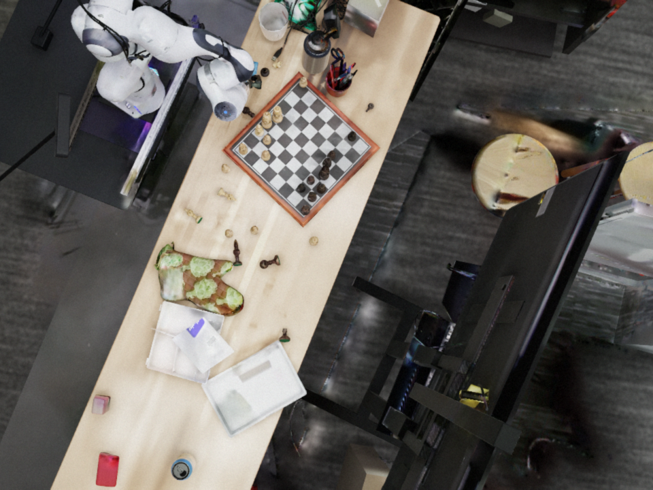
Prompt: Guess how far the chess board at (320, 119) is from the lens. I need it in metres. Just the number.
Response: 2.54

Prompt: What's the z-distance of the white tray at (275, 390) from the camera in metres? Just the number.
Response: 2.46

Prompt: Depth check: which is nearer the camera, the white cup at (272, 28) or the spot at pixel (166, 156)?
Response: white cup at (272, 28)

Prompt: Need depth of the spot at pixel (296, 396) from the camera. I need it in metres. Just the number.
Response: 2.45

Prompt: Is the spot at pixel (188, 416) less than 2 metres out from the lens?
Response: nope

